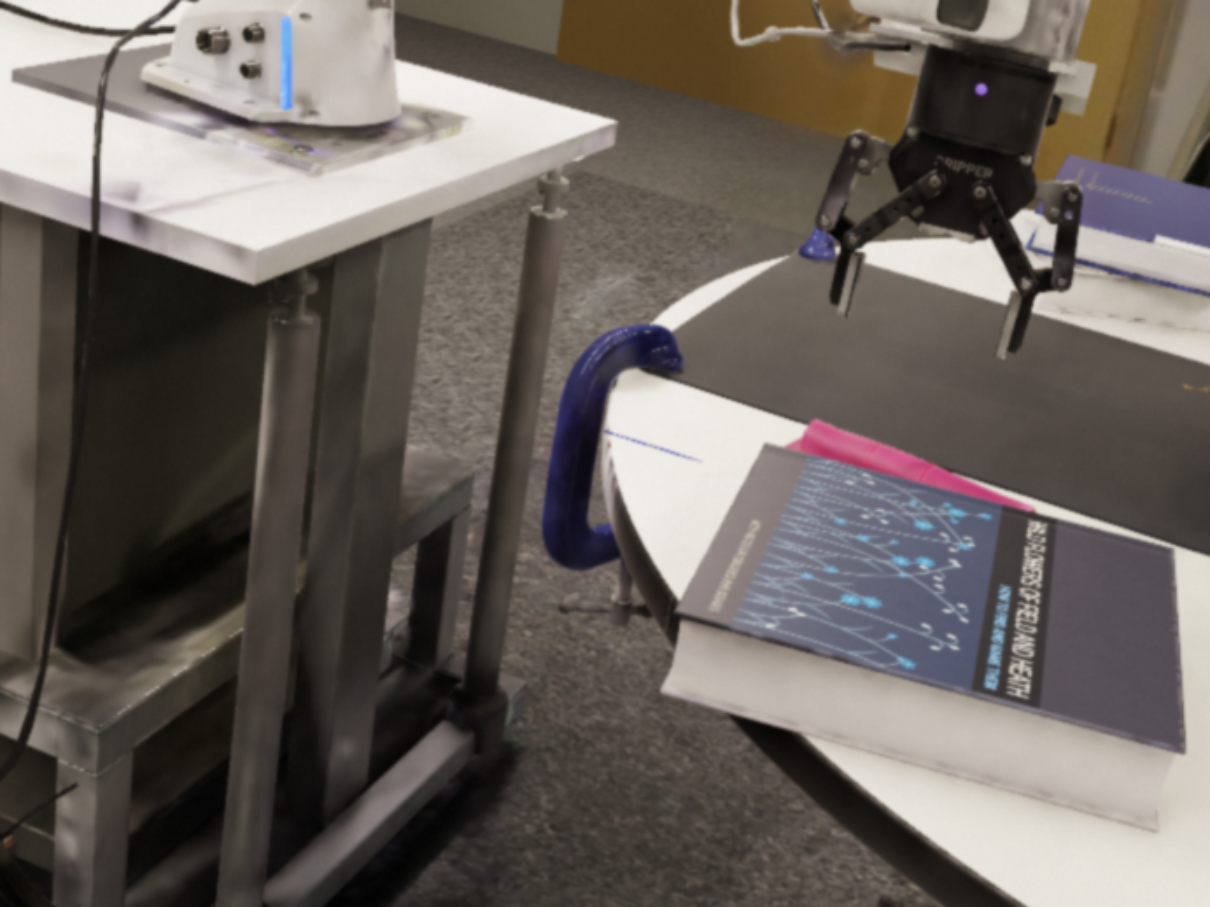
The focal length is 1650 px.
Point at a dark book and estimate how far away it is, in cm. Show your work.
Position in the image: (904, 569)
Opposite edges: (700, 561), (1183, 695)
Size in the image = √((1183 - 700)² + (695 - 561)²) = 501 px
Real size ≈ 23.5 cm
Depth = focal length × real size / size in the image = 1650 × 23.5 / 501 = 77.4 cm
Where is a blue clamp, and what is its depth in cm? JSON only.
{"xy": [566, 550], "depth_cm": 112.8}
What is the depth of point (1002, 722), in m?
0.75
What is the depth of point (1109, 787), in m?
0.75
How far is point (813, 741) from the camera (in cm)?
76.2
